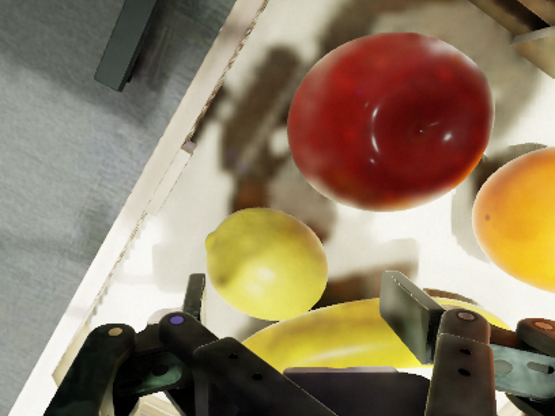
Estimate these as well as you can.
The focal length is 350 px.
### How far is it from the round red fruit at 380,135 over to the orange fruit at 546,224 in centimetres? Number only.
8.8

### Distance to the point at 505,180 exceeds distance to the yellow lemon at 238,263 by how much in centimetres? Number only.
3.0

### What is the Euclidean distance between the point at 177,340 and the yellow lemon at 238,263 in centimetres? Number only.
5.9

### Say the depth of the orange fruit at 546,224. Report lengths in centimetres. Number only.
16.7

